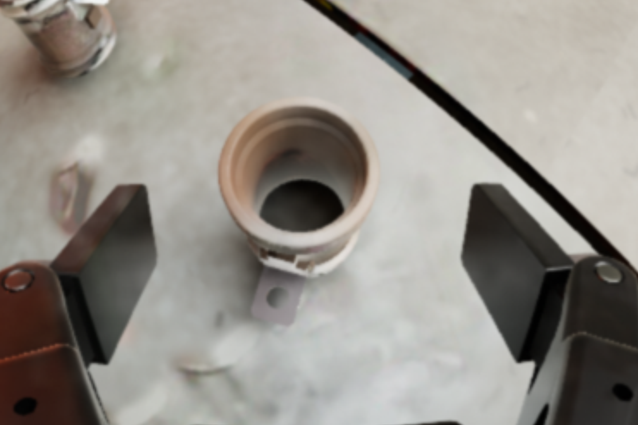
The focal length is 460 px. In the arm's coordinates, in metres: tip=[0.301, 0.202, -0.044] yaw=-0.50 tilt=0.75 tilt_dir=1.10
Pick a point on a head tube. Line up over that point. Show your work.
Head tube: at (281, 131)
Where the gripper would land: (310, 238)
Offset right in the picture ≈ -0.011 m
Offset up in the picture ≈ 0.045 m
Picture right, in the arm's axes = (cos(yaw), sin(yaw)) = (cos(-0.50), sin(-0.50)) = (0.878, -0.479)
Picture up, in the arm's axes = (-sin(yaw), cos(yaw)) = (0.479, 0.878)
Move = offset right · picture right + offset up · picture up = -0.011 · (0.878, -0.479) + 0.045 · (0.479, 0.878) = (0.012, 0.045) m
New position = tip + move = (0.301, 0.202) + (0.012, 0.045) = (0.313, 0.247) m
Distance to move = √(0.012² + 0.045²) = 0.047 m
Lined up before moving (within 0.02 m)? 0.047 ≥ 0.02, so no
